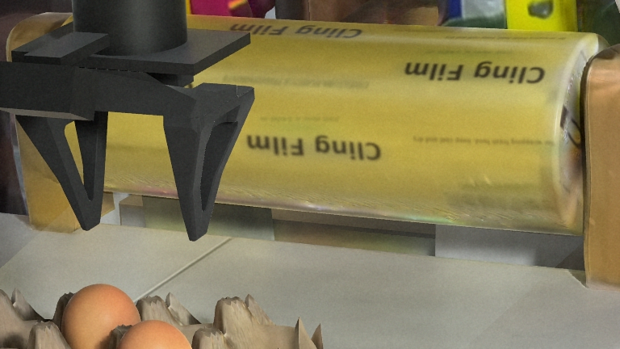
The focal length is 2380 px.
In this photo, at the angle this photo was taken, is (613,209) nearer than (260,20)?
Yes

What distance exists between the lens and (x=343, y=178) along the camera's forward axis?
4.827 ft

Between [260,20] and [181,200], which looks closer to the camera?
[181,200]

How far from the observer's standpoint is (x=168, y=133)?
46.08 inches

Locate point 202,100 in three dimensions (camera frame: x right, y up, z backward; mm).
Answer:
(-53, 36, -1163)

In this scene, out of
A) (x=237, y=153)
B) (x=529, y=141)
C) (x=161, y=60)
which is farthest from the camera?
(x=237, y=153)

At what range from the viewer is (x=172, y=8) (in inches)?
46.34

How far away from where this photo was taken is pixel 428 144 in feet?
4.709

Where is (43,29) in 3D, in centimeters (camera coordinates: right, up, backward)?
(-17.8, 9.7, -158.9)

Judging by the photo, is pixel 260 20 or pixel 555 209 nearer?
pixel 555 209

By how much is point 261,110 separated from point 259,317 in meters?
0.183

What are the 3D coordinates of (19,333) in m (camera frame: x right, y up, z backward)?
(-0.164, -0.090, -1.347)

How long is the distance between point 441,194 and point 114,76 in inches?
12.96

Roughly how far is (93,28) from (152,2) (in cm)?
3.2

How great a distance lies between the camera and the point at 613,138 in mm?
1411

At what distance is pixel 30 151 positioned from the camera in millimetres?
1601

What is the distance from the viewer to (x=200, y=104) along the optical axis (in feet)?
3.811

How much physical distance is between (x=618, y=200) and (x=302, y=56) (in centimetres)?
21.9

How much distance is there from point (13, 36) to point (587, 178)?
41.2cm

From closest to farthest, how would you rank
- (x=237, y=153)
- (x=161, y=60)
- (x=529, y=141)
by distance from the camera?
(x=161, y=60), (x=529, y=141), (x=237, y=153)

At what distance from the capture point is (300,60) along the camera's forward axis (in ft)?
4.876

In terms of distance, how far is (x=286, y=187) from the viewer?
1497 millimetres
